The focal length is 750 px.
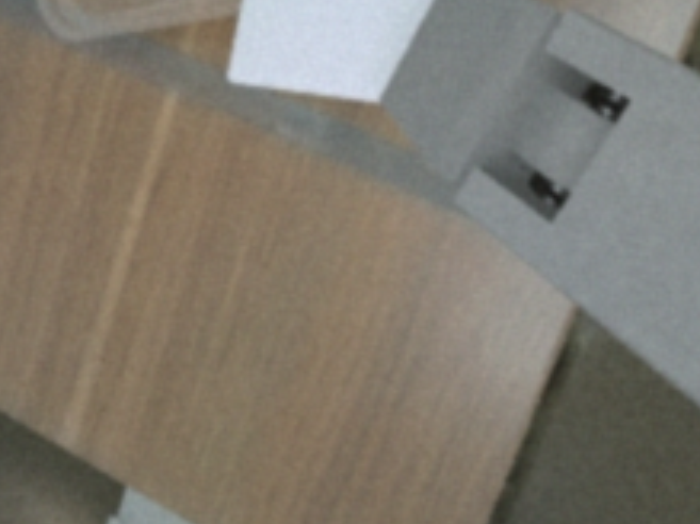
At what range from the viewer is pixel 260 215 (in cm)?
36.8

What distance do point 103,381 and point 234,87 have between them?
176 mm

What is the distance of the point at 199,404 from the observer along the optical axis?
40.0 cm

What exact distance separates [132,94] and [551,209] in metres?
0.310

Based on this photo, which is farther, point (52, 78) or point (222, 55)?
point (52, 78)

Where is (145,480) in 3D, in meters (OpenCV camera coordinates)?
(-0.107, 0.114, 0.420)

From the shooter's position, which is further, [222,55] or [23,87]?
[23,87]

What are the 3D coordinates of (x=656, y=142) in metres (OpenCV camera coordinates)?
(0.043, -0.017, 0.099)

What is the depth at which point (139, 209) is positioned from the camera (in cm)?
39.3

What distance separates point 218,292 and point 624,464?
999 mm

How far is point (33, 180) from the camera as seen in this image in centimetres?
41.5

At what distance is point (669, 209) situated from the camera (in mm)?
98

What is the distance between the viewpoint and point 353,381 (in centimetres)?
36.6

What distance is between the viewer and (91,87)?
391 mm

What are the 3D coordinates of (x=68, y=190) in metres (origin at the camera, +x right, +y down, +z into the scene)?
(-0.148, -0.040, 0.407)

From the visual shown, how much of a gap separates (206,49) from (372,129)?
9.5 centimetres

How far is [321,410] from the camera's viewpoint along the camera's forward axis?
37.5 cm

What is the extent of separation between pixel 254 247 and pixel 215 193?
0.110 feet

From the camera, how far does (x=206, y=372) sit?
1.296 ft

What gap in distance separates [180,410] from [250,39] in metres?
0.240
